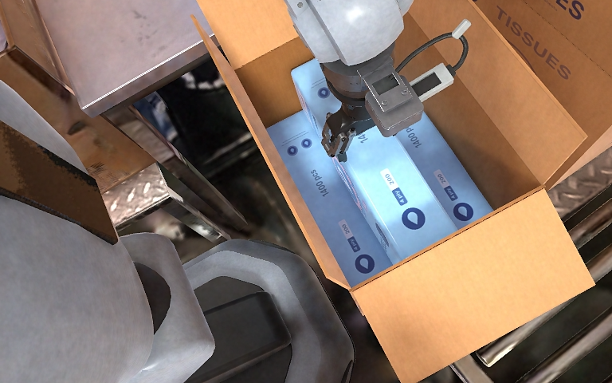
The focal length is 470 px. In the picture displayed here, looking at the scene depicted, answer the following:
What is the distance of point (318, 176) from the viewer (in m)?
0.784

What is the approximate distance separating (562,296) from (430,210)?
0.181 meters

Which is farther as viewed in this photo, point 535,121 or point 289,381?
point 289,381

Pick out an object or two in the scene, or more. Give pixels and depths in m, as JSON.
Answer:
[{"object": "roller conveyor roller", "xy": [595, 331], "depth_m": 0.792}]

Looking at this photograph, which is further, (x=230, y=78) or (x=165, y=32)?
(x=165, y=32)

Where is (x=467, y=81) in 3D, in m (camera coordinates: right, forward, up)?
(0.205, 0.597, 0.139)

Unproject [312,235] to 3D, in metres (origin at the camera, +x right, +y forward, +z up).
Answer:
(0.007, 0.475, -0.045)

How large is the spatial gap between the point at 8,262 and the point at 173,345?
32.8 centimetres

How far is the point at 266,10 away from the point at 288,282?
0.646 metres

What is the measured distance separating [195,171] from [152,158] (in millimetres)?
100

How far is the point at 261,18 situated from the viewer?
0.652 m

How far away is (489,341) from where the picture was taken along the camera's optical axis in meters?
0.548

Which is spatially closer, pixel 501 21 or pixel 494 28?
pixel 494 28

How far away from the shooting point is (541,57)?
67.3 cm

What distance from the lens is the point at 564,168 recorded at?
788 mm

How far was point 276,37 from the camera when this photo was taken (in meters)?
0.670

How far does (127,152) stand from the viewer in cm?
96.1

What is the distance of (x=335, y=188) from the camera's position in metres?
0.772
